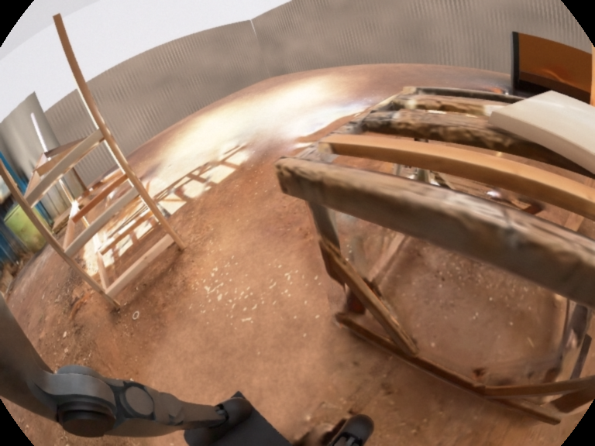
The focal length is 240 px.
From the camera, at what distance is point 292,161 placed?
0.990 feet

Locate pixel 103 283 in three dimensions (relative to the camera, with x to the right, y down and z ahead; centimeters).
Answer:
(-87.1, 26.9, 79.5)

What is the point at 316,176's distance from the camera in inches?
10.50

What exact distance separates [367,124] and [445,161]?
0.214m

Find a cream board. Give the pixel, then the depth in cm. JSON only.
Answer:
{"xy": [545, 123], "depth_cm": 16.9}

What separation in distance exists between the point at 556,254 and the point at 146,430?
20.43 inches

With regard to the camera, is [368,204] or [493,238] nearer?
[493,238]

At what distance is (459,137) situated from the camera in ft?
0.918

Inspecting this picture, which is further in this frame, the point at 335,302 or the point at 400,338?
the point at 335,302

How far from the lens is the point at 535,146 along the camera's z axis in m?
0.193

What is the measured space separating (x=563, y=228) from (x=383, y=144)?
21.8 cm

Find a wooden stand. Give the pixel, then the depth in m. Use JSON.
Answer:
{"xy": [499, 235], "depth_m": 0.138}

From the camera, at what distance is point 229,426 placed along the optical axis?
0.369 m

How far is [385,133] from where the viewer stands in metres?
0.373

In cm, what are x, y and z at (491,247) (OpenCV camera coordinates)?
(15.8, 2.0, 14.8)

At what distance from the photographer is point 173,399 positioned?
285mm

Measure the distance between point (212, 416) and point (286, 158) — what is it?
0.494m

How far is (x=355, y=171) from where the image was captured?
23.9 centimetres

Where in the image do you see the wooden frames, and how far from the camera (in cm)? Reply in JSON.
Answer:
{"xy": [80, 149], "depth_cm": 53.1}

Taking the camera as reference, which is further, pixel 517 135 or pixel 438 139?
pixel 438 139
